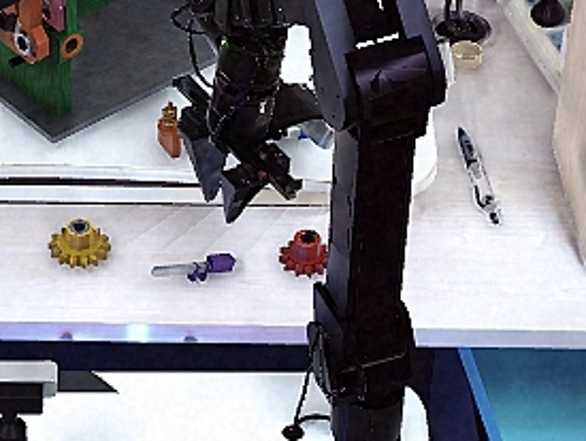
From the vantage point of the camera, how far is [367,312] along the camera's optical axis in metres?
2.11

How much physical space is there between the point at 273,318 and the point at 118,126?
25.5 centimetres

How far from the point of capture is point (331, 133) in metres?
2.33

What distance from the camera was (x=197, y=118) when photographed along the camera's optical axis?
230.9 centimetres

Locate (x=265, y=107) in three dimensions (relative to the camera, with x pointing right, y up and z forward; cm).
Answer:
(-2.4, 9.8, 226.3)

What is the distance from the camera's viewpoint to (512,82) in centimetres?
263.9

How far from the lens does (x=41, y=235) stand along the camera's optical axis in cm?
242.1

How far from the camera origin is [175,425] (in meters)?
2.20

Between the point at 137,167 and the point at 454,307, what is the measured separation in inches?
12.64

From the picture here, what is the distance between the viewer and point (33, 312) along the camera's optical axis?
7.677 ft

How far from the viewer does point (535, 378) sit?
2679 mm

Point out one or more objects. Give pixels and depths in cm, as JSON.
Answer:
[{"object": "red gear", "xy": [303, 260], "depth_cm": 239.4}, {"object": "yellow gear", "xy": [77, 246], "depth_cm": 238.5}]

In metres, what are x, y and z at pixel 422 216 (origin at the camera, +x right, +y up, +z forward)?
(0.123, 0.004, 2.471)

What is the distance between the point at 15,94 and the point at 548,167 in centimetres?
52.0
